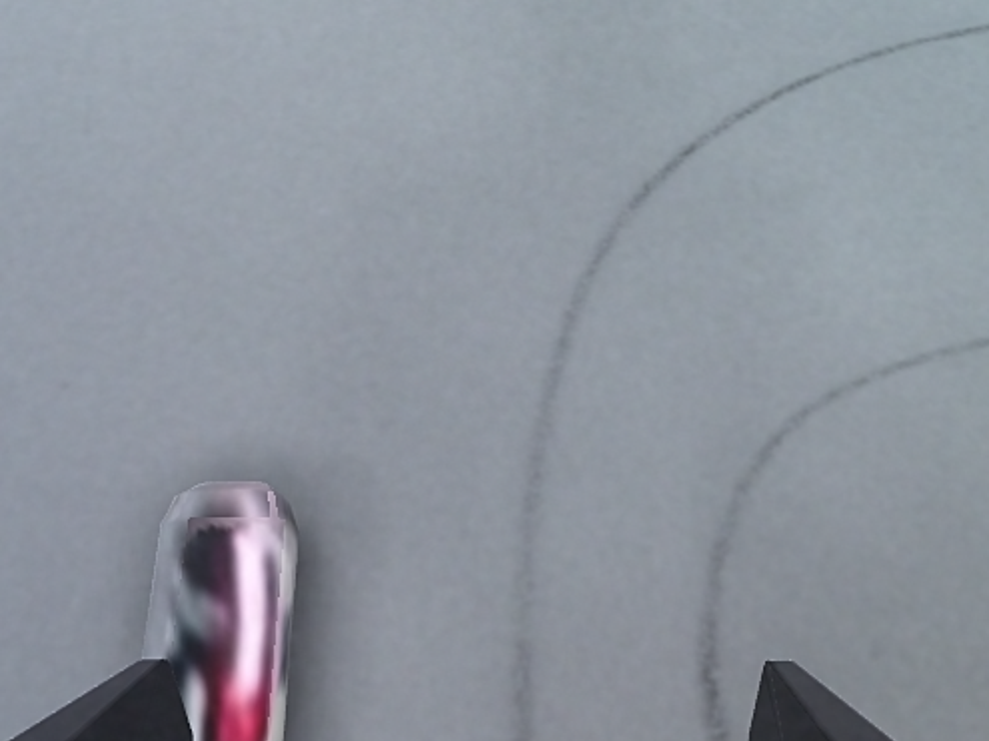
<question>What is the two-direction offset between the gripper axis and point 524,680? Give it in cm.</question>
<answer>The alignment correction needed for point 524,680 in the end effector's frame is 0.6 centimetres to the right and 5.0 centimetres down.</answer>
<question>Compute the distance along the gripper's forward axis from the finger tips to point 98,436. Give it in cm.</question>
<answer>About 9.3 centimetres, forward only.</answer>
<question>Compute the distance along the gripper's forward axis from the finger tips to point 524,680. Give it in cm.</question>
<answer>About 5.1 centimetres, forward only.</answer>
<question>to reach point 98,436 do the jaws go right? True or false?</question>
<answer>false</answer>
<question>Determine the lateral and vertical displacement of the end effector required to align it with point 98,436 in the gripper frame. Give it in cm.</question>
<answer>It's 9.0 centimetres to the left and 1.6 centimetres down.</answer>
